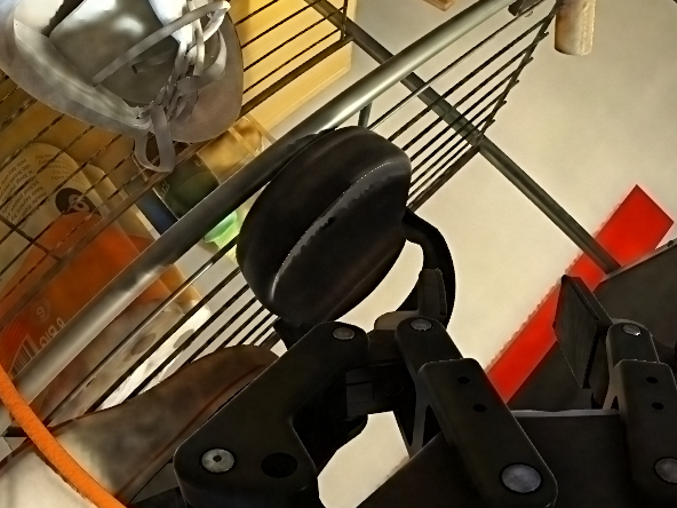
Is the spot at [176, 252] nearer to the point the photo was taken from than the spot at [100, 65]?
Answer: yes
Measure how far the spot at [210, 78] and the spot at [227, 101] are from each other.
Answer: 12.6 centimetres
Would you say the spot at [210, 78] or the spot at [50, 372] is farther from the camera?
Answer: the spot at [210, 78]
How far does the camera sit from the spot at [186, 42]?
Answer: 23.9 centimetres
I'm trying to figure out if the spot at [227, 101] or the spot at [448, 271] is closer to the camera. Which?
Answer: the spot at [448, 271]
